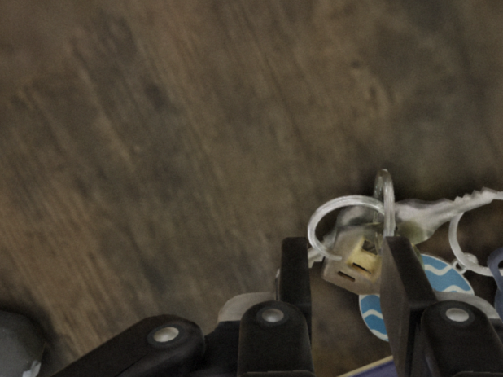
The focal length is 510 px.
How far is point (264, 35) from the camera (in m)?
0.165
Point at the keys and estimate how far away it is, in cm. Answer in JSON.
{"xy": [371, 227], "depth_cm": 17.7}
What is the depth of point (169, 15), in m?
0.165
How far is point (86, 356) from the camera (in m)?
0.082
